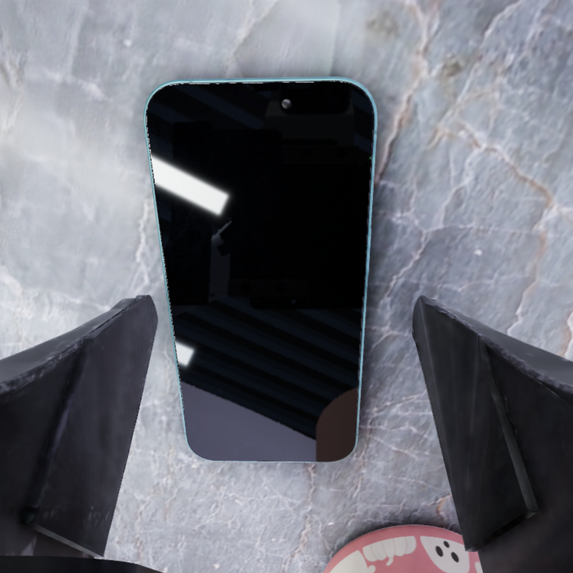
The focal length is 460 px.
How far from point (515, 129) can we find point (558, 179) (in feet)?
0.078

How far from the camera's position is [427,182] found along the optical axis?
0.157 m

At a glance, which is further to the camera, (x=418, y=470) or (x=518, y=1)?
(x=418, y=470)

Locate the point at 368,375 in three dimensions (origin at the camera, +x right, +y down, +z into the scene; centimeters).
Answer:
(3.3, 3.6, 18.7)

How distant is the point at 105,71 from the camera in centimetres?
14.5

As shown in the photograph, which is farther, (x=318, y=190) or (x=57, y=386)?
(x=318, y=190)

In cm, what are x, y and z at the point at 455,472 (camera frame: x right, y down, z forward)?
(4.3, 4.8, 11.9)

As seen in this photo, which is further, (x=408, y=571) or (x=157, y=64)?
(x=408, y=571)

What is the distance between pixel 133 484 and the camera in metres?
0.210

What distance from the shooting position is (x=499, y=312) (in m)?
0.175

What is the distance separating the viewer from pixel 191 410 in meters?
0.183

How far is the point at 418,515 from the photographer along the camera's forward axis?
215 millimetres

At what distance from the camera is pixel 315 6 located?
138mm

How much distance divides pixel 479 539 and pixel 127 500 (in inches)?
6.52

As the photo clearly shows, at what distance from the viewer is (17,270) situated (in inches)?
6.73

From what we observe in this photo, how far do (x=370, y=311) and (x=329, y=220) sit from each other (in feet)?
0.144

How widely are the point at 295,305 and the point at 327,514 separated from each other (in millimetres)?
114
